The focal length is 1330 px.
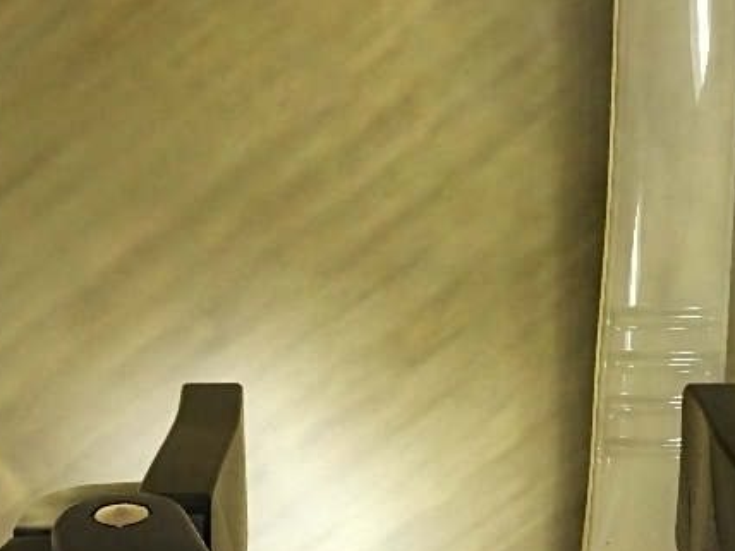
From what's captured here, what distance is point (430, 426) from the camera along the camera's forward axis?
243 mm

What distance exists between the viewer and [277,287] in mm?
237

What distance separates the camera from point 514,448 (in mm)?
243

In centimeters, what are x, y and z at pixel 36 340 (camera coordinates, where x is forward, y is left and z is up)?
(24.0, 6.0, -1.2)

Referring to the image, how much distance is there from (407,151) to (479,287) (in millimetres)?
28

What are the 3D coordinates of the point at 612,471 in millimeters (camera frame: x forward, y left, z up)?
(227, -42, -34)

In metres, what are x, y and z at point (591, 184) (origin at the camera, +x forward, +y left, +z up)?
(0.233, -0.039, 0.016)

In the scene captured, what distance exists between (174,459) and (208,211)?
106 millimetres

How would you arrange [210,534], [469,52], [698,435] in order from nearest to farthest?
[210,534] < [698,435] < [469,52]

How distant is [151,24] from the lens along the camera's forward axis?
227 mm

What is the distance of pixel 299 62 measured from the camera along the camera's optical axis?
228 mm

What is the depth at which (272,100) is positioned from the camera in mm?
230

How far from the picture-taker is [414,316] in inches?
9.38

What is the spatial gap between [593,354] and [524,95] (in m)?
0.048

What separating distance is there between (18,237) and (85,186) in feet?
0.051

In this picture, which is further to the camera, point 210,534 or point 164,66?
point 164,66

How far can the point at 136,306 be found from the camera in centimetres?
23.8

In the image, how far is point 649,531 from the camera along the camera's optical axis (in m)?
0.230

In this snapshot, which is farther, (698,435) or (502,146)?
(502,146)

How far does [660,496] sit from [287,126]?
0.091 meters

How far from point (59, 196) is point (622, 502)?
11.2 cm

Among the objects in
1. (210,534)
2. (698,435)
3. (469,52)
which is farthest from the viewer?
(469,52)

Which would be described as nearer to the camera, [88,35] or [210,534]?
[210,534]
